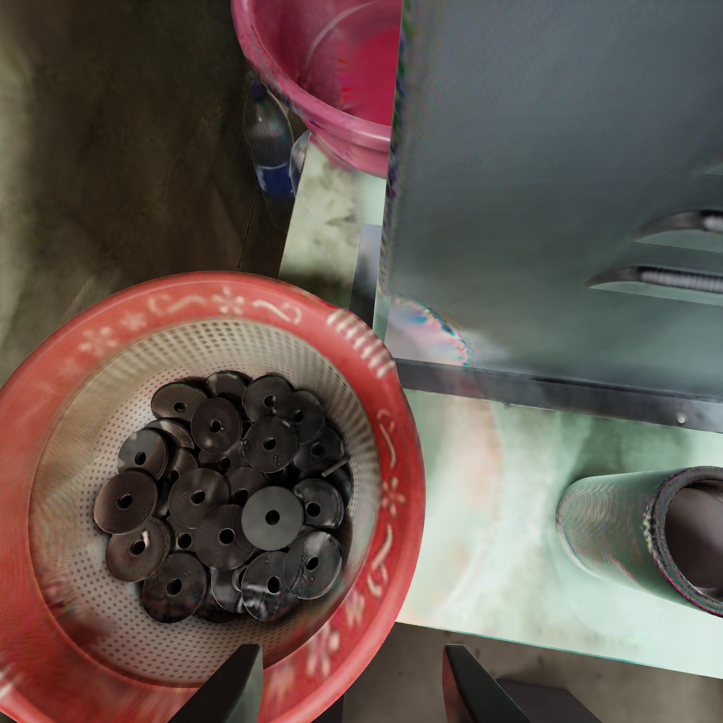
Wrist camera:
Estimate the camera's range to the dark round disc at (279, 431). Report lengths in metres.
about 0.245 m
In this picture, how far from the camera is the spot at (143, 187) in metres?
about 0.506 m
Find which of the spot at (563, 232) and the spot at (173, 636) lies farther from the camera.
the spot at (173, 636)
